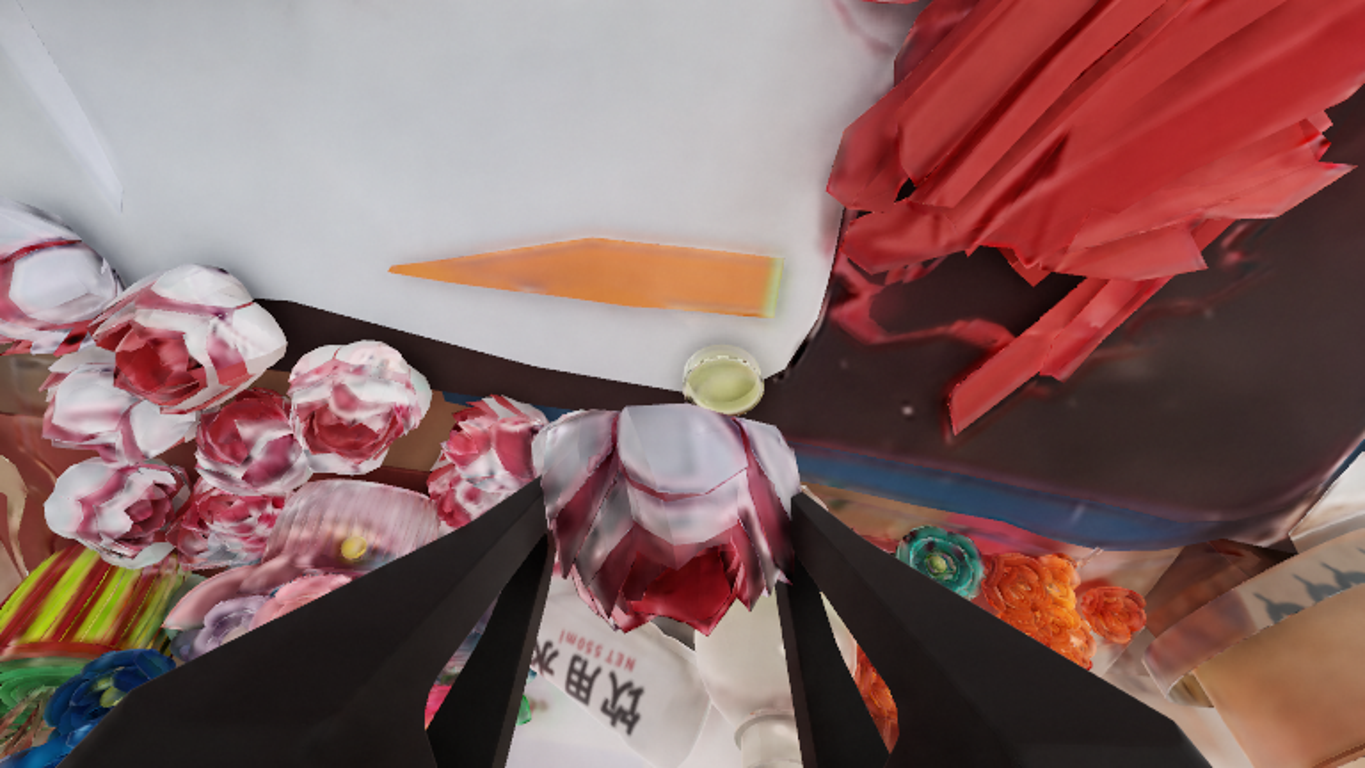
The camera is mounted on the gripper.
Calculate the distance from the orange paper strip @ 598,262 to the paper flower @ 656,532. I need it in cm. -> 12.5 cm
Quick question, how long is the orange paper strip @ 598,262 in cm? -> 12.1 cm
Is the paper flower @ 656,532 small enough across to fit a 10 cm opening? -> Yes
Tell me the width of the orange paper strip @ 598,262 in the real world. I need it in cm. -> 2.4 cm
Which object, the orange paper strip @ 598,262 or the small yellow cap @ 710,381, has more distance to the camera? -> The small yellow cap
